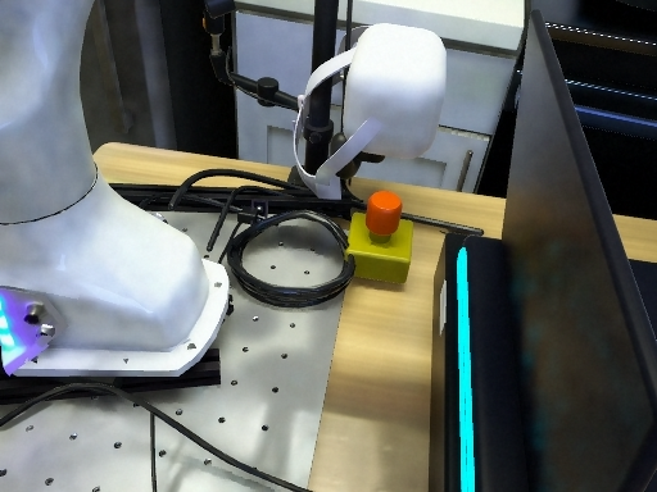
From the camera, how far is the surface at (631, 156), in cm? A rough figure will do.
102 cm
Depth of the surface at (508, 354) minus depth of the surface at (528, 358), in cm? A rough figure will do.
7 cm
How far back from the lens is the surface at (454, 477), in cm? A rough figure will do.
41 cm
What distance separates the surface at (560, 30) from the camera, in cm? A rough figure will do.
93 cm
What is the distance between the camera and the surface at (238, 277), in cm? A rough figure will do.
61 cm
